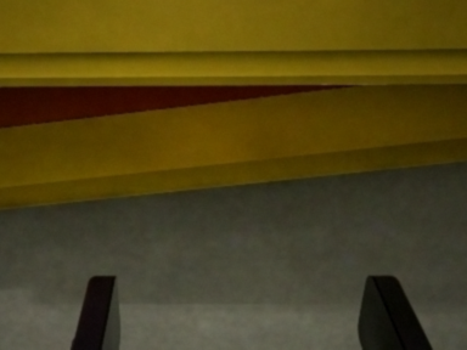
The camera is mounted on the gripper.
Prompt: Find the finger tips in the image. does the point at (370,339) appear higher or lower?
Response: lower

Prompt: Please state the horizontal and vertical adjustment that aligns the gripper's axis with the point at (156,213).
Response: left 2.9 cm, down 3.8 cm

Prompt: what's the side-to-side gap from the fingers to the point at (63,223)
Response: left 7.3 cm

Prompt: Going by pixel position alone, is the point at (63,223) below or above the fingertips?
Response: above

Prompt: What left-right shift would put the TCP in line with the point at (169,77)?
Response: left 1.9 cm

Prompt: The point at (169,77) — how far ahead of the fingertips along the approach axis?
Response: 2.7 cm

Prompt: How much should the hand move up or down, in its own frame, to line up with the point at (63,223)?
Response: down 4.4 cm

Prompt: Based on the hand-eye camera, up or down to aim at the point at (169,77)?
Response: up

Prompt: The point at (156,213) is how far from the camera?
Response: 25.4 cm

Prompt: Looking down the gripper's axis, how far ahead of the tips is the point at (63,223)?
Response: 10.1 cm

